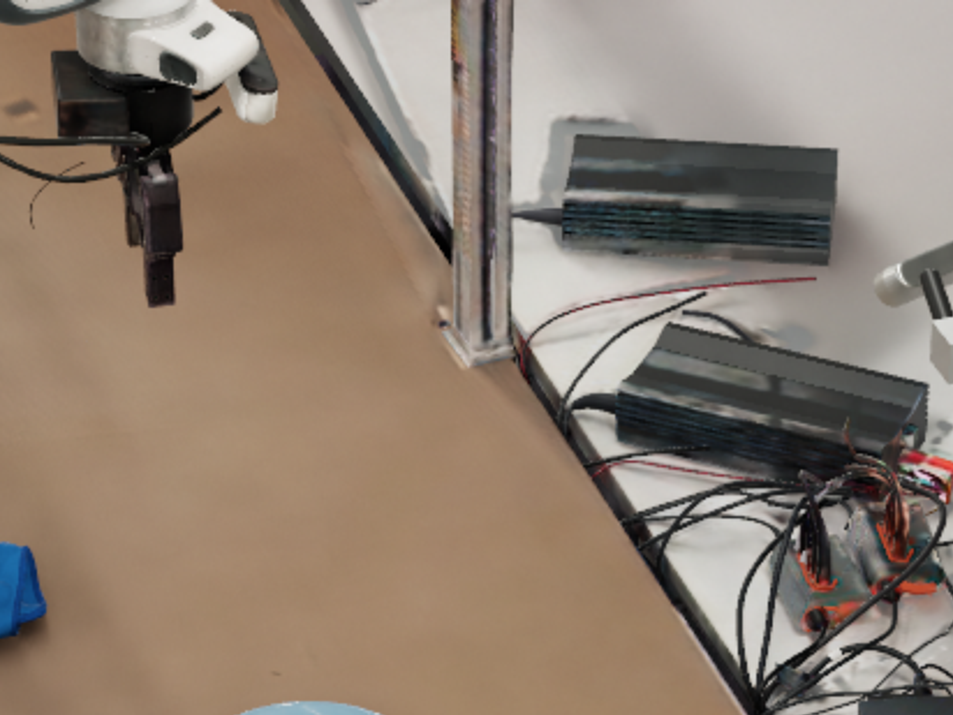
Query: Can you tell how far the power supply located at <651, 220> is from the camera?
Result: 5.16 m
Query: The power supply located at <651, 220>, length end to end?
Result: 0.24 m
